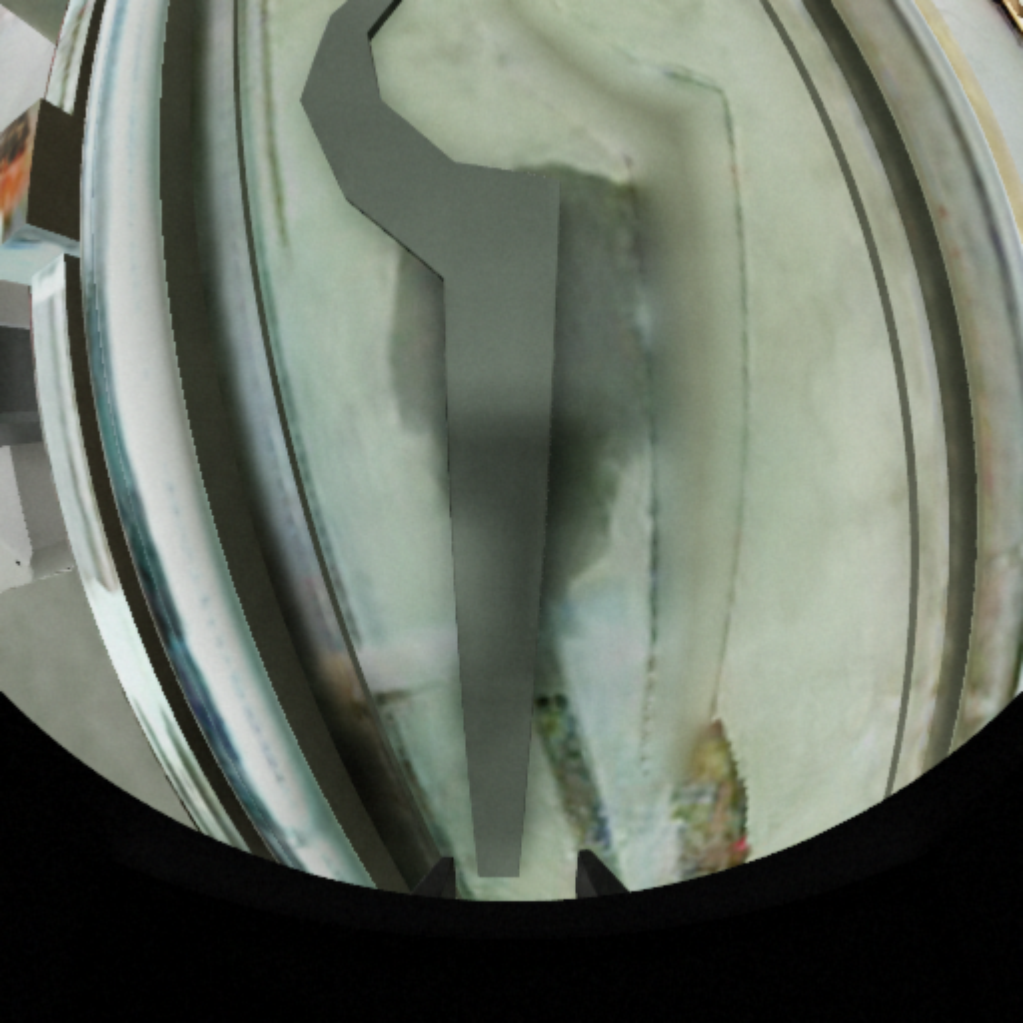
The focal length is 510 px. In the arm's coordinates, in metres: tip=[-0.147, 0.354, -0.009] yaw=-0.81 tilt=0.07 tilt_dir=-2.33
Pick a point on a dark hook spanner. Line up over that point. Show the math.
Dark hook spanner: at (498, 630)
Where the gripper would land: (514, 776)
Offset right in the image ≈ -0.004 m
Offset up in the image ≈ 0.052 m
Image right, in the arm's axes = (cos(yaw), sin(yaw)) = (cos(-0.81), sin(-0.81)) = (0.689, -0.724)
Image up, in the arm's axes = (-sin(yaw), cos(yaw)) = (0.724, 0.689)
Move = offset right × image right + offset up × image up = -0.004 × (0.689, -0.724) + 0.052 × (0.724, 0.689) = (0.035, 0.039) m
Goal = tip + move = (-0.147, 0.354) + (0.035, 0.039) = (-0.112, 0.393) m
Distance to move = √(0.035² + 0.039²) = 0.052 m
Lined up before moving (within 0.02 m)? 0.052 ≥ 0.02, so no
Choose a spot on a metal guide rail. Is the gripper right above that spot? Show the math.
Metal guide rail: at (238, 492)
Where the gripper would land: (514, 776)
Offset right in the image ≈ -0.077 m
Offset up in the image ≈ 0.092 m
Image right, in the arm's axes = (cos(yaw), sin(yaw)) = (cos(-0.81), sin(-0.81)) = (0.689, -0.724)
Image up, in the arm's axes = (-sin(yaw), cos(yaw)) = (0.724, 0.689)
Move = offset right × image right + offset up × image up = -0.077 × (0.689, -0.724) + 0.092 × (0.724, 0.689) = (0.014, 0.119) m
Goal = tip + move = (-0.147, 0.354) + (0.014, 0.119) = (-0.133, 0.473) m
Distance to move = √(0.014² + 0.119²) = 0.120 m
Lined up (within 0.02 m)? 0.120 ≥ 0.02, so no
